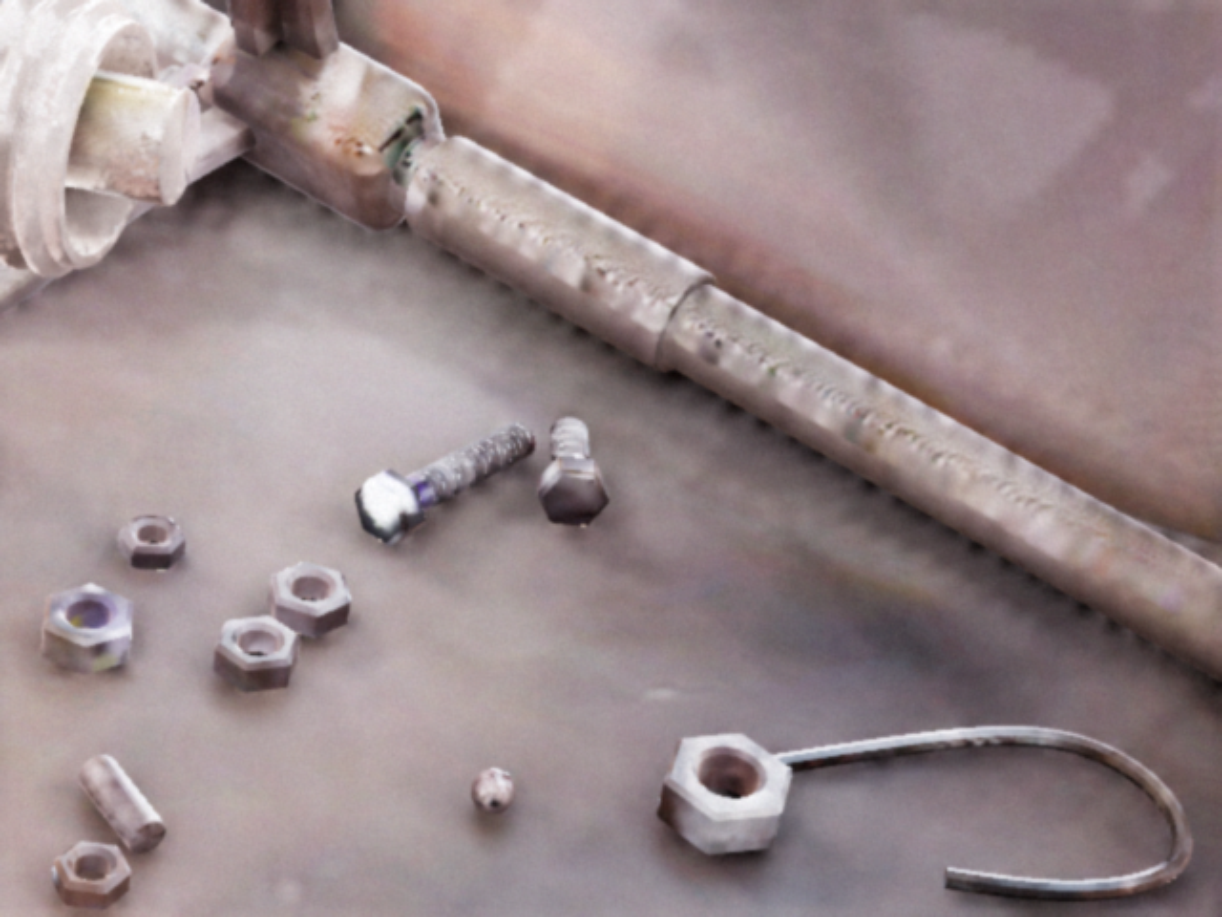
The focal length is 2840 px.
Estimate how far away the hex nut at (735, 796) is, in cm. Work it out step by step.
Real size ≈ 1.5 cm
Opposite edges: (664, 778), (782, 809)
Size in pixels = √((782 − 664)² + (809 − 778)²) = 122 px
Distance = focal length × real size / size in pixels = 2840 × 1.5 / 122 = 34.9 cm
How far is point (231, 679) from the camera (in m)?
0.36
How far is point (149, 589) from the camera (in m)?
0.38
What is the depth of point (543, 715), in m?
0.37
